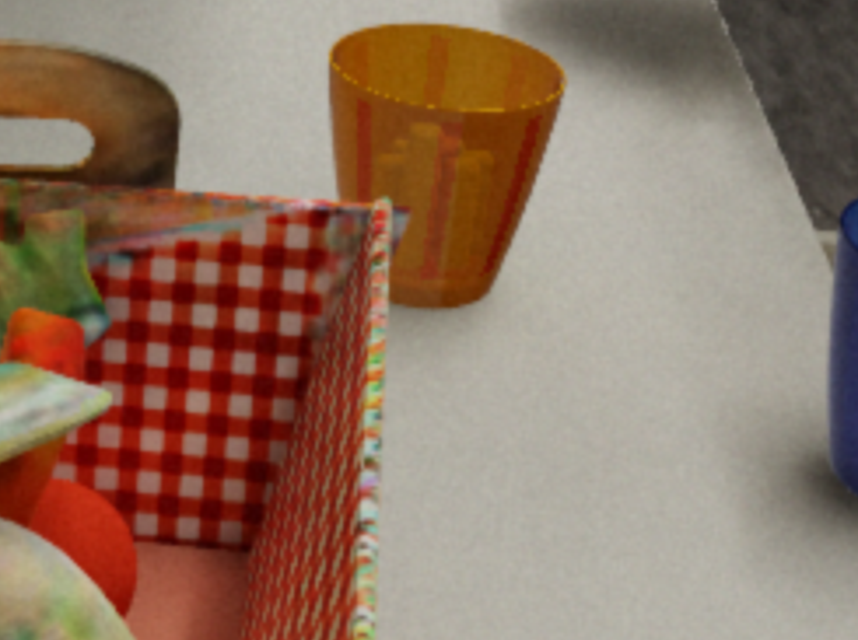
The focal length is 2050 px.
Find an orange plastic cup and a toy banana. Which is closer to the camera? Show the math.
Orange plastic cup: at (457, 92), depth ≈ 72.3 cm
Toy banana: at (12, 620), depth ≈ 39.1 cm
Compare the depths: 39.1 < 72.3
Answer: toy banana
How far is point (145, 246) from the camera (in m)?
0.535
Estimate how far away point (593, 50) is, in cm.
93.9
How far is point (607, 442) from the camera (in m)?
0.629
